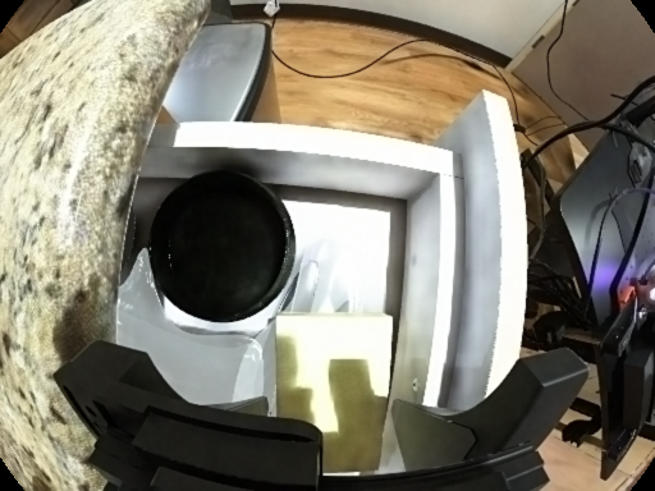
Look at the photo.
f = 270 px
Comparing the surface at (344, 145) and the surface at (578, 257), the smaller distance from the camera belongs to the surface at (344, 145).
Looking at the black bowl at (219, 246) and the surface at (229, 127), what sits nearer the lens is the surface at (229, 127).
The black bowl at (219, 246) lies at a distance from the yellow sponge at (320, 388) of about 0.110 m.
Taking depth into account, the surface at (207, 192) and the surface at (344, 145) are 0.102 m apart.
